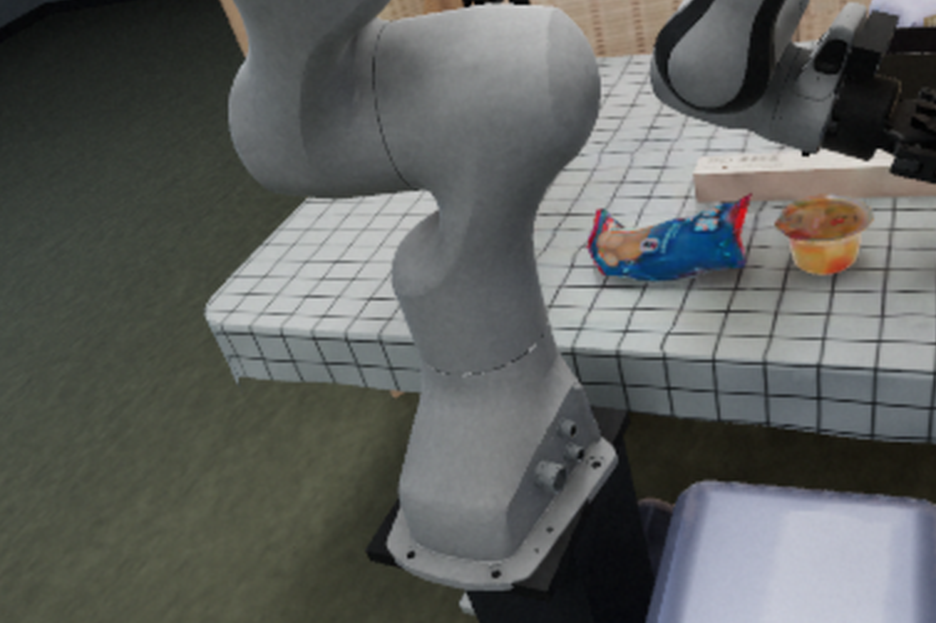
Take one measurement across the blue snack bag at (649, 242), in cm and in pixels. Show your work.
True size ≈ 16.6 cm
Opposite edges: (588, 249), (739, 234)
Size in the image = √((739 − 588)² + (249 − 234)²) = 152 px
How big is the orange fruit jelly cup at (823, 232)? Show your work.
True size ≈ 8.6 cm
Opposite edges: (792, 250), (869, 208)
Size in the image = √((869 − 792)² + (250 − 208)²) = 88 px
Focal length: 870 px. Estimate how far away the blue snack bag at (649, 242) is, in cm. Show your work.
Distance from the camera = focal length × true size ÷ size in the image = 870 × 16.6 ÷ 152 = 95.0 cm
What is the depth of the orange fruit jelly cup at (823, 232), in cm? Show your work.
Distance from the camera = focal length × true size ÷ size in the image = 870 × 8.6 ÷ 88 = 85.0 cm
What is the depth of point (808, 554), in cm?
61.8
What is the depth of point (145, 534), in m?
1.919
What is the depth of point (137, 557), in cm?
187.1
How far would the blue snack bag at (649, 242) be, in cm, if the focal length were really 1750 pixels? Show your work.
Distance from the camera = focal length × true size ÷ size in the image = 1750 × 16.6 ÷ 152 = 191.1 cm
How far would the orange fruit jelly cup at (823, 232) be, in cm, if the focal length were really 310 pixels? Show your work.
Distance from the camera = focal length × true size ÷ size in the image = 310 × 8.6 ÷ 88 = 30.3 cm
